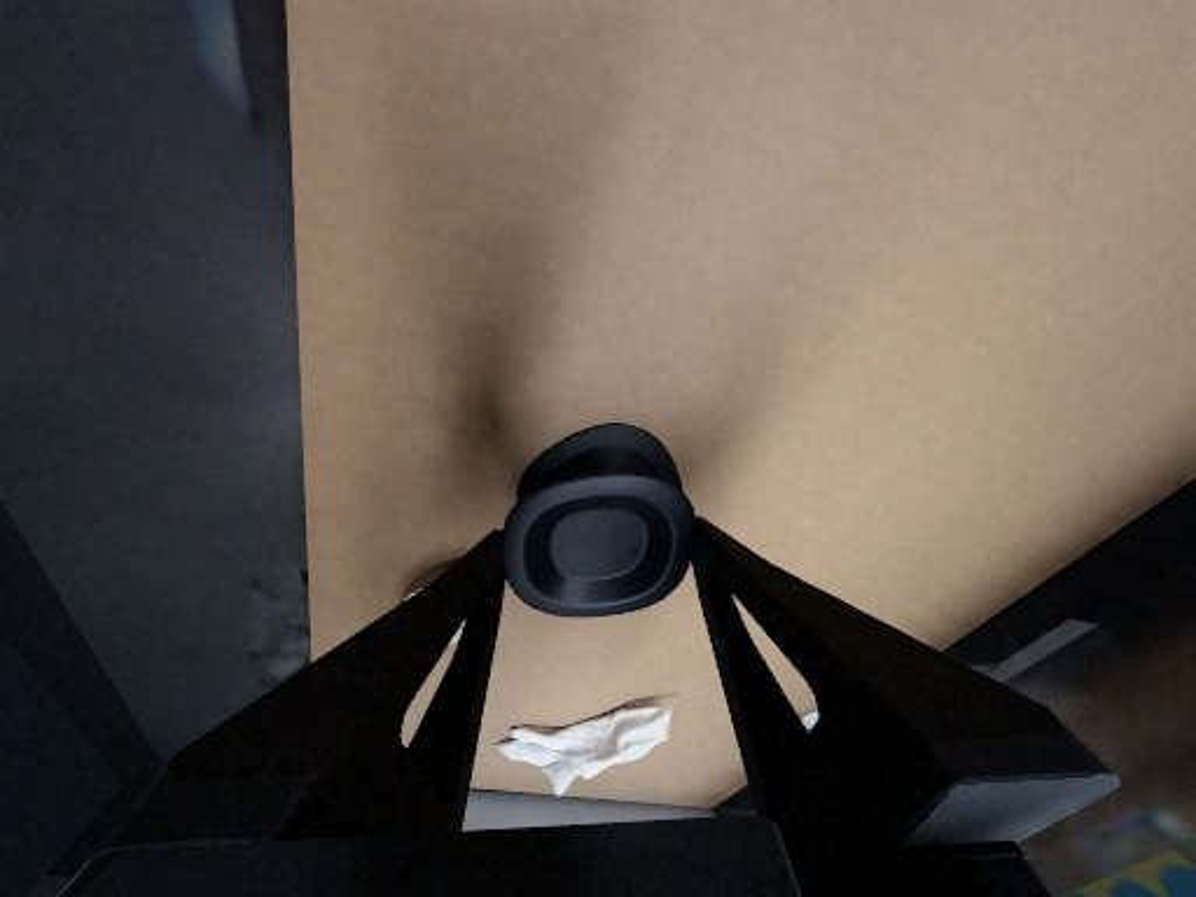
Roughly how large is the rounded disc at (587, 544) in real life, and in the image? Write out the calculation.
Real span ≈ 6.0 cm
Edge pixels: (502, 544), (693, 544)
Span in the image = 693 − 502 = 191 px
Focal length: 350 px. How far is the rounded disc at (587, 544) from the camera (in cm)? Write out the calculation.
Depth = focal length × real span ÷ span in the image = 350 × 6.0 ÷ 191 = 11.0 cm
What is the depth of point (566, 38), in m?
0.073
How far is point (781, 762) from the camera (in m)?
0.076
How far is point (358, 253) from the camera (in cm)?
9.1
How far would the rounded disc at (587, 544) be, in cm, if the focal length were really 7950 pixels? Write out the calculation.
Depth = focal length × real span ÷ span in the image = 7950 × 6.0 ÷ 191 = 249.7 cm
